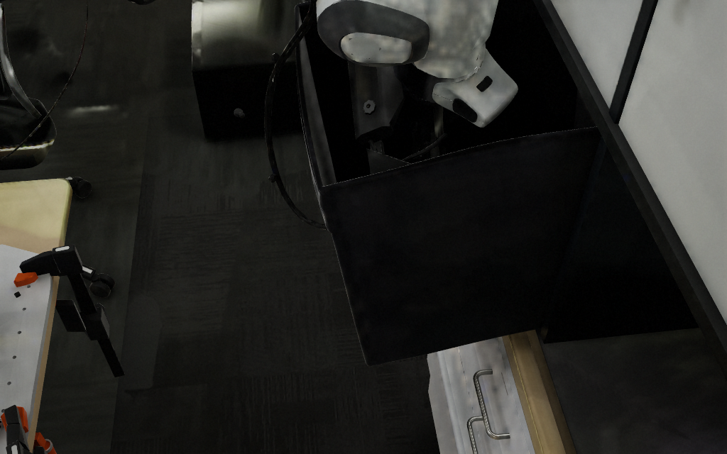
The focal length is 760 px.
How far does the camera sit from point (x=636, y=256) in centimetres? Use a full sentence. Answer: Relative to the camera, point (x=636, y=256) sits at a depth of 82.5 centimeters.
How far does the camera sit from point (x=493, y=389) in centimetres? Use a full sentence. Answer: Relative to the camera, point (x=493, y=389) sits at a depth of 109.0 centimeters.
How far does the camera sit from point (x=243, y=13) in centimetres? Use a full sentence. Answer: Relative to the camera, point (x=243, y=13) sits at a depth of 253.3 centimeters.
How far does the camera sit from point (x=691, y=418) in centimetres? Use a full sentence. Answer: Relative to the camera, point (x=691, y=418) sits at a depth of 87.0 centimeters.
How far does the camera sit from point (x=213, y=386) in centimetres? Use a full sentence. Answer: Relative to the camera, point (x=213, y=386) sits at a depth of 191.5 centimeters.
How far does the camera sit from point (x=290, y=170) in centimetres? Use a full sentence. Answer: Relative to the camera, point (x=290, y=170) sits at a depth of 244.4 centimeters.
Please tell me the depth of point (x=348, y=10) as seen from the camera. [centimetres] Use a full sentence. Answer: As far as I can tell, point (x=348, y=10) is 71.5 centimeters from the camera.
